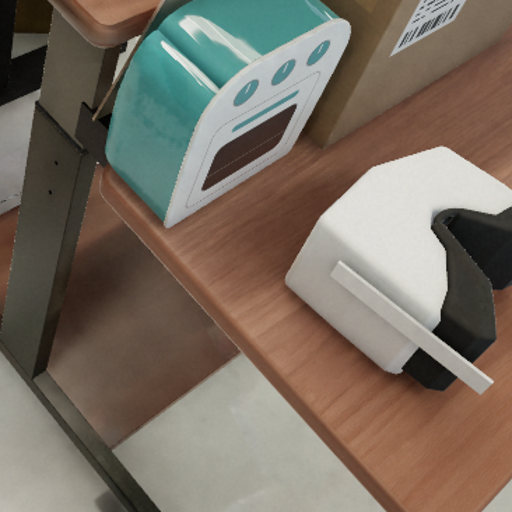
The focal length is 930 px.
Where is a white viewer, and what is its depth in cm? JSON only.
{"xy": [411, 302], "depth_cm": 67.5}
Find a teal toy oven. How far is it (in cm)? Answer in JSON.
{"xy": [234, 41], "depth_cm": 67.4}
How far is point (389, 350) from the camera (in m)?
0.717
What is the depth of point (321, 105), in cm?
85.3
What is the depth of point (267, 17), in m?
0.698
